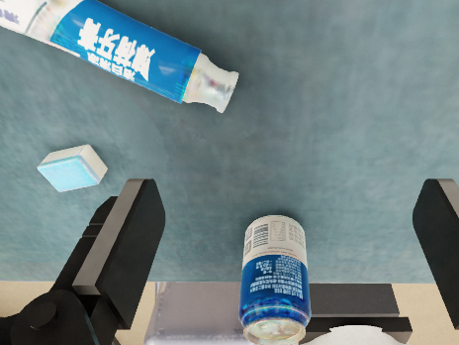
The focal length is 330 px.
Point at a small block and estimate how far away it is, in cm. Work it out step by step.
Position in the image: (55, 170)
Endpoints: (68, 148), (77, 188)
Apparent span = √((77 − 68)² + (188 − 148)²) = 41 px
Physical span ≈ 3.6 cm
Distance from the camera = focal length × physical span ÷ apparent span = 330 × 3.6 ÷ 41 = 29.0 cm
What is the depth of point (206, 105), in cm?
27.2
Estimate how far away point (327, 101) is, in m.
0.270
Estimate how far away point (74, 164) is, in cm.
28.1
